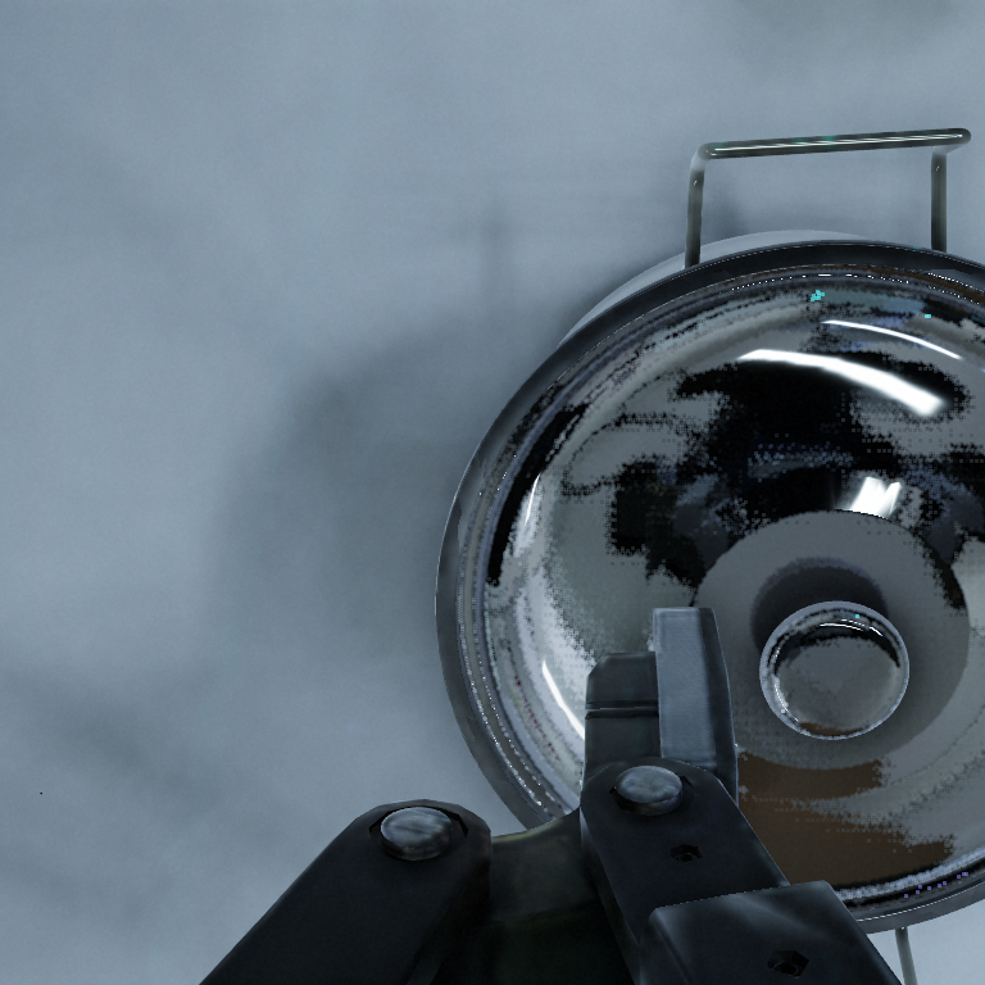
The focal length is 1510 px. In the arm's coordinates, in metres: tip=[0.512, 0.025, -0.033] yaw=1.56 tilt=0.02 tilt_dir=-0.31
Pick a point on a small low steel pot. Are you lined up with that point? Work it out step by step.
Small low steel pot: at (735, 258)
Spot straight below the gripper: (863, 646)
Offset right in the image ~ -0.014 m
Offset up in the image ~ 0.043 m
Image right, in the arm's axes = (cos(yaw), sin(yaw)) = (cos(1.56), sin(1.56)) = (0.011, 1.000)
Image up, in the arm's axes = (-sin(yaw), cos(yaw)) = (-1.000, 0.011)
Move = offset right * image right + offset up * image up = -0.014 * (0.011, 1.000) + 0.043 * (-1.000, 0.011) = (-0.043, -0.014) m
Target = tip + move = (0.512, 0.025) + (-0.043, -0.014) = (0.469, 0.011) m
Distance to move = sqrt((-0.043)**2 + (-0.014)**2) = 0.045 m
Lined up (within 0.02 m)? 0.045 >= 0.02, so no
